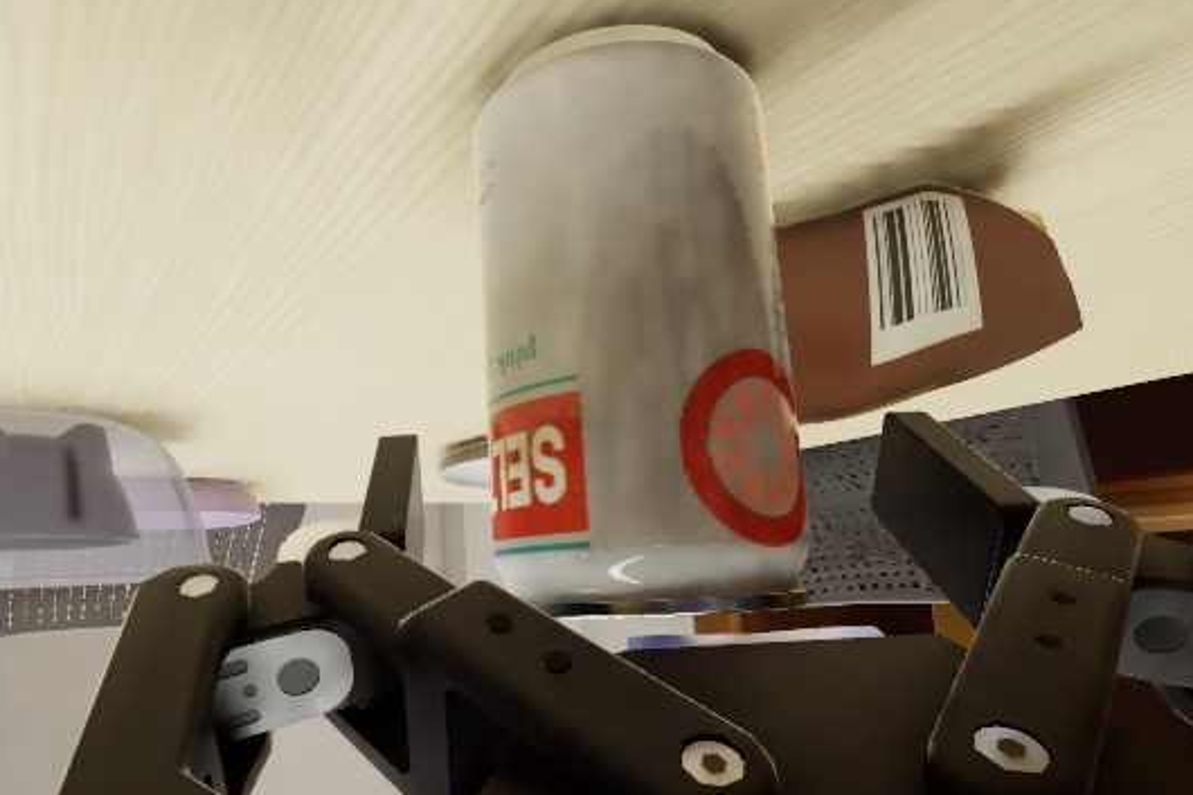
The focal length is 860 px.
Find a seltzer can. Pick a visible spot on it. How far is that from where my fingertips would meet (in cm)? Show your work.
Where the fingertips would meet: at (636, 444), depth ≈ 17.3 cm
Seltzer can: at (669, 140), depth ≈ 14.6 cm
Forward = object depth - fingertip depth = 14.6 - 17.3 = -2.7 cm
Right of the fingertips ≈ 0.1 cm
Down from the fingertips ≈ -5.2 cm
Total distance = √(forward² + right² + down²) = √((-2.7)² + 0.1² + (-5.2)²) = 5.9 cm
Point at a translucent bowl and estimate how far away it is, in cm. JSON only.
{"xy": [37, 514], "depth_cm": 39.0}
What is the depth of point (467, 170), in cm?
20.9
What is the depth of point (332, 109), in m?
0.180
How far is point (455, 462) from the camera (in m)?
0.604
